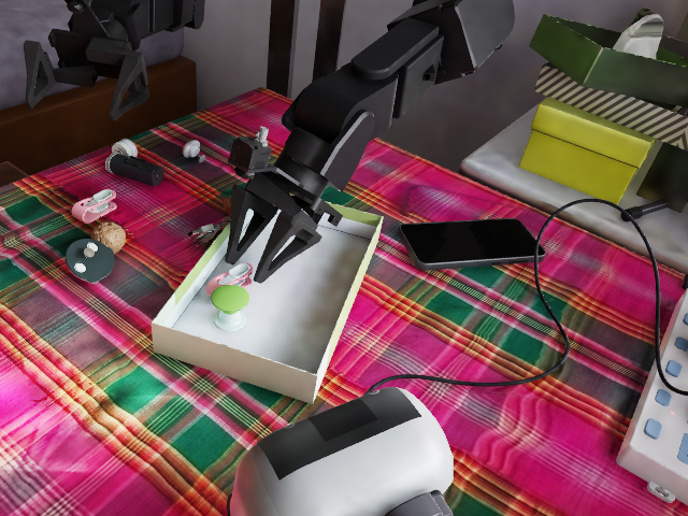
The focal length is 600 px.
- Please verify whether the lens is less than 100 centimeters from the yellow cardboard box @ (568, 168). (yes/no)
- yes
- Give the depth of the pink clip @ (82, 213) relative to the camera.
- 63.9 centimeters
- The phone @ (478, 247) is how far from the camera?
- 70.3 centimeters
